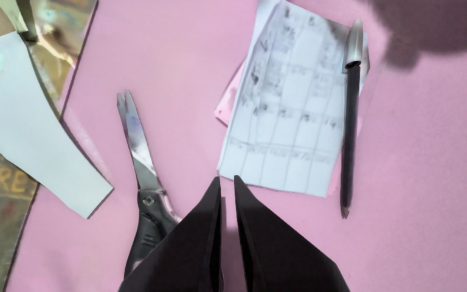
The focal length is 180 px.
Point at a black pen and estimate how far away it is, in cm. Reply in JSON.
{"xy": [348, 200], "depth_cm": 16.6}
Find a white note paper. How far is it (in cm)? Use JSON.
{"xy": [297, 55], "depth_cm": 16.2}
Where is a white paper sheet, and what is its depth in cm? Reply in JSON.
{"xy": [66, 174], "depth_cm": 15.2}
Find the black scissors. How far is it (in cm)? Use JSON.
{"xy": [155, 199], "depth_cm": 15.5}
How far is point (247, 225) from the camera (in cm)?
6.3
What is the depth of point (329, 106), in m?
0.167
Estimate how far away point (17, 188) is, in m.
0.153
